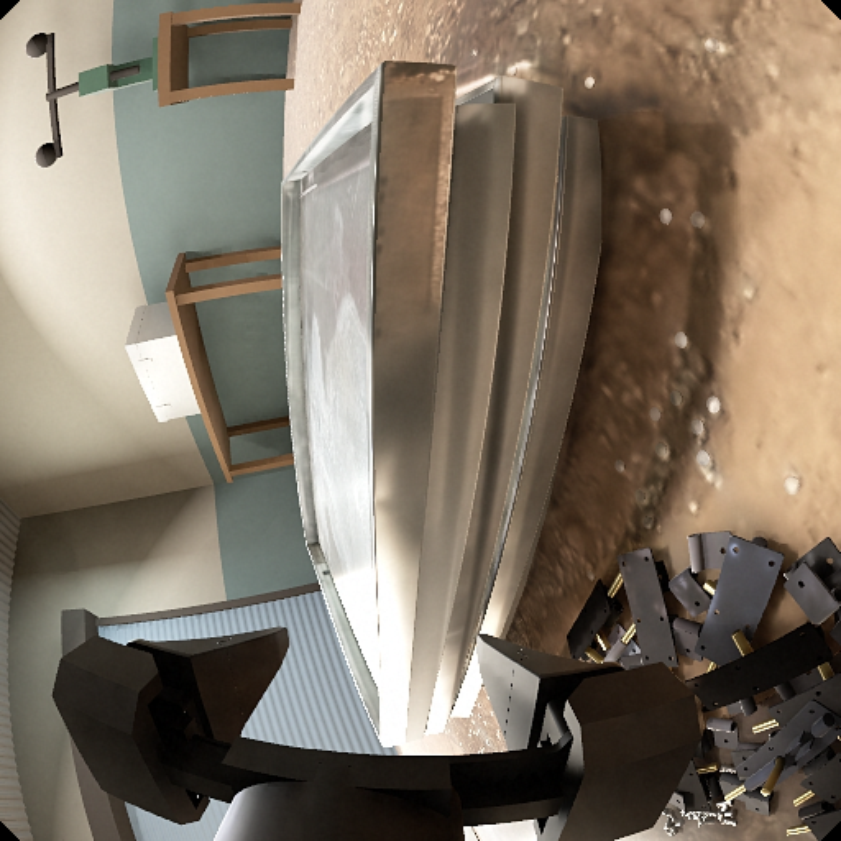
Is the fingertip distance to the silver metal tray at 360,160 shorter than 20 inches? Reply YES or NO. YES.
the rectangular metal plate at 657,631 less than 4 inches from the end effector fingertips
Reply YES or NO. NO.
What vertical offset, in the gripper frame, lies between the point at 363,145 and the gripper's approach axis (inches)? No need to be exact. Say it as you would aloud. Eleven inches up.
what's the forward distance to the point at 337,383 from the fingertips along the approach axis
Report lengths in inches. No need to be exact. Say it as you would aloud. Eight inches.
